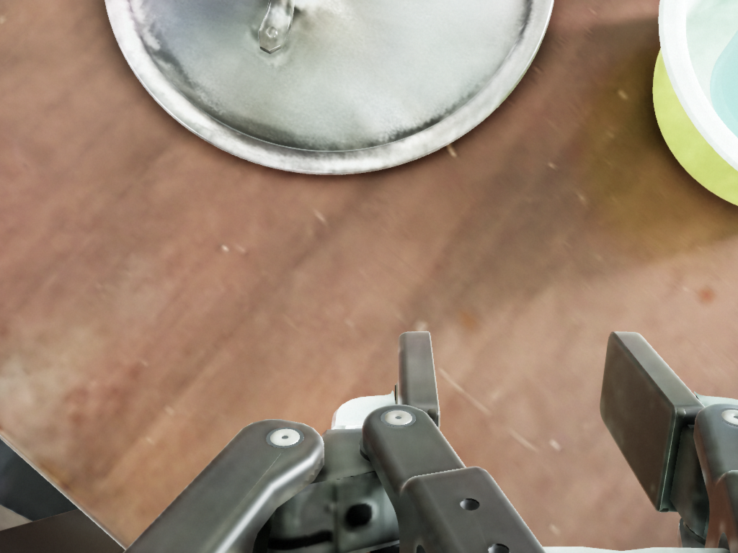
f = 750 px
(1) What left-right and up-down translation of the end effector aligns it with the spot at (713, 136), leaving depth alone, in centimetres? Answer in a sentence.
Solution: Slide 8.0 cm to the right and 3.8 cm up.
(2) The spot at (219, 224) and the spot at (73, 225), which one is more close to the robot fingers? Answer in a sentence.
Solution: I'd say the spot at (219, 224).
(3) What's the approach distance from the fingertips to the spot at (713, 136), in centimetres? Tell me briefly.
Solution: About 9.6 cm.
